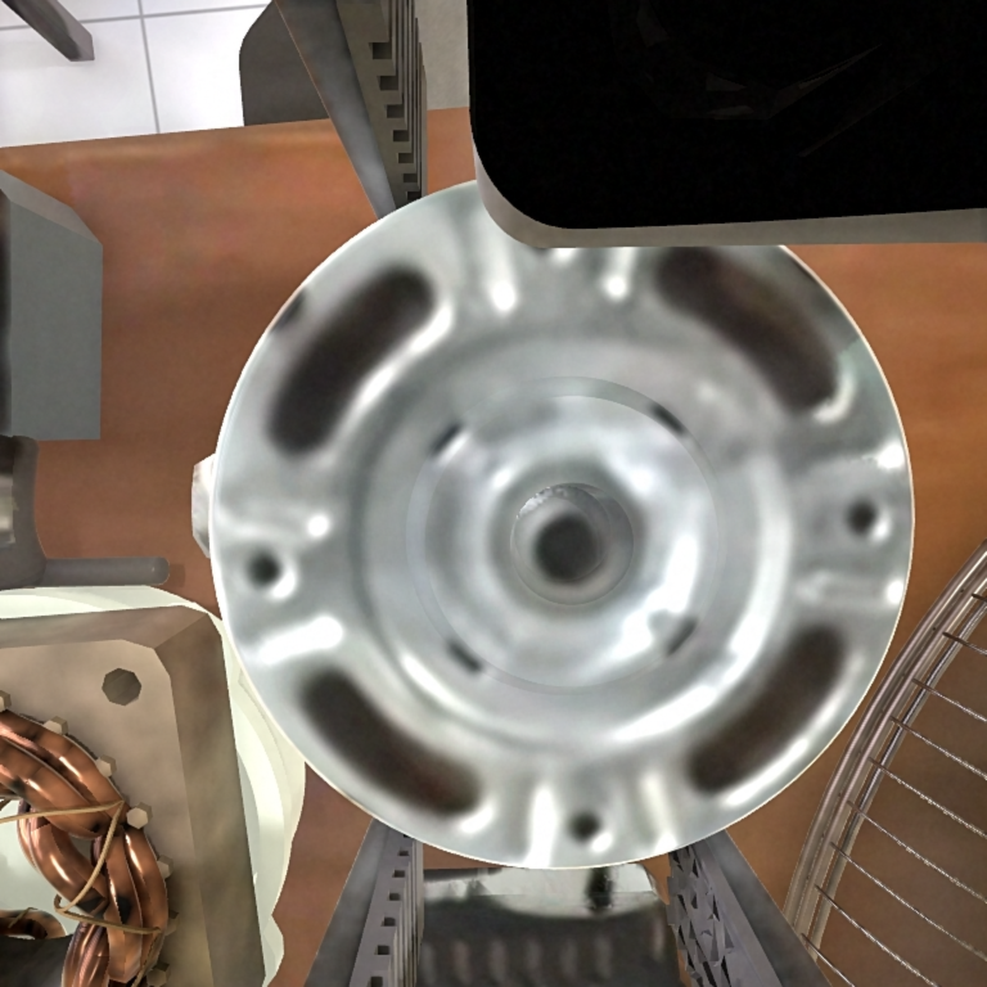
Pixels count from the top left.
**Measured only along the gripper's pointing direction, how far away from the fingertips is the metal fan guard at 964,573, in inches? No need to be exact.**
2 in

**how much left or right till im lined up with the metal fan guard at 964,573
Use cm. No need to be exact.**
12 cm to the right

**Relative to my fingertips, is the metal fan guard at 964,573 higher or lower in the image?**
higher

